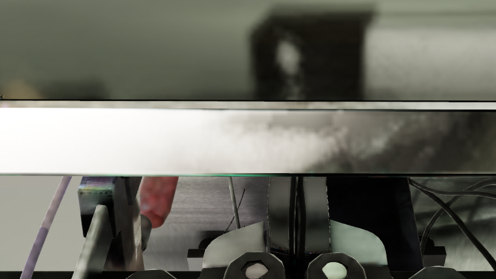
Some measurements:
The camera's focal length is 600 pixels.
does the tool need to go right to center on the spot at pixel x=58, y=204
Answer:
nope
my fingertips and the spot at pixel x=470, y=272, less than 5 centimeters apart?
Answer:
nope
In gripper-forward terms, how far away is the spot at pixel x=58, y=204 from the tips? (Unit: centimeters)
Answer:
6.4 centimeters
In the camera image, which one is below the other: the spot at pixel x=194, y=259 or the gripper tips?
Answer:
the spot at pixel x=194, y=259
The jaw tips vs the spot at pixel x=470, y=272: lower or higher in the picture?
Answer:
higher
